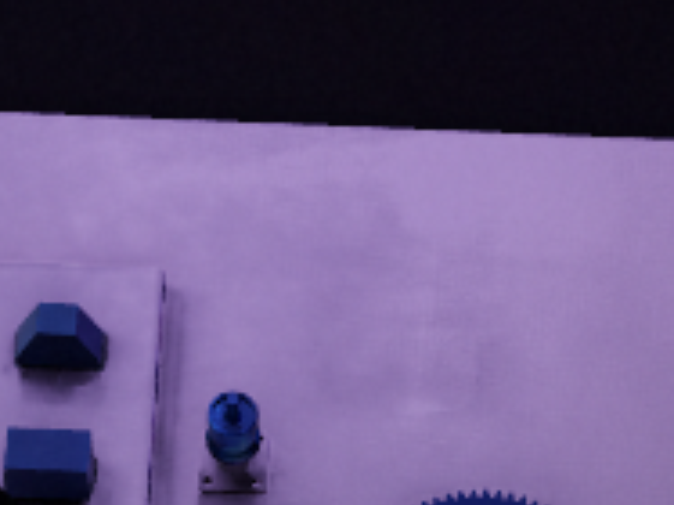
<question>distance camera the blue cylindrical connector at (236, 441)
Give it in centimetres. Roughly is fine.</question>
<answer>114 centimeters</answer>
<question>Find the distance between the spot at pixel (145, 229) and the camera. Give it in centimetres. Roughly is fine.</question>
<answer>120 centimeters</answer>
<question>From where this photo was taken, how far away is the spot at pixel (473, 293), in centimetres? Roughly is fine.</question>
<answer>119 centimeters</answer>
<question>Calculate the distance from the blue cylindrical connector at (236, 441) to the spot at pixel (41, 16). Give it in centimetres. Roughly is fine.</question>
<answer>16 centimeters</answer>
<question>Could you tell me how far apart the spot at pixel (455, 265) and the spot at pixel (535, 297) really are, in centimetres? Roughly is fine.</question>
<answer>2 centimeters</answer>
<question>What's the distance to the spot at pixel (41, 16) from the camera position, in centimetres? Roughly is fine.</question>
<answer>124 centimeters</answer>
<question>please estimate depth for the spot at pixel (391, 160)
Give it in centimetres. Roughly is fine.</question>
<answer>121 centimeters</answer>
